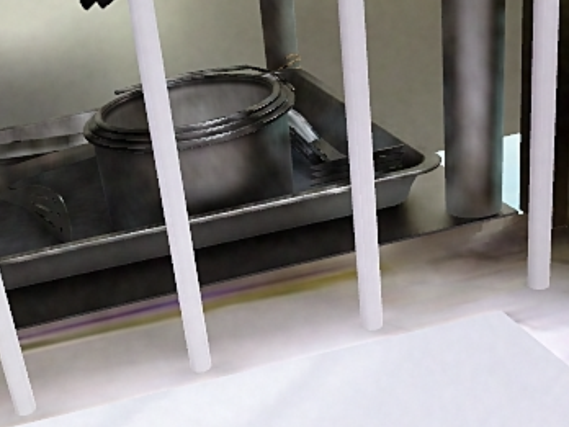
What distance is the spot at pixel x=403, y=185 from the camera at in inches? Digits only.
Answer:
27.4
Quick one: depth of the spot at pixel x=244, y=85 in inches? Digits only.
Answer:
30.0
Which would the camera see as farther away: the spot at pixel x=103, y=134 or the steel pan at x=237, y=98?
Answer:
steel pan at x=237, y=98
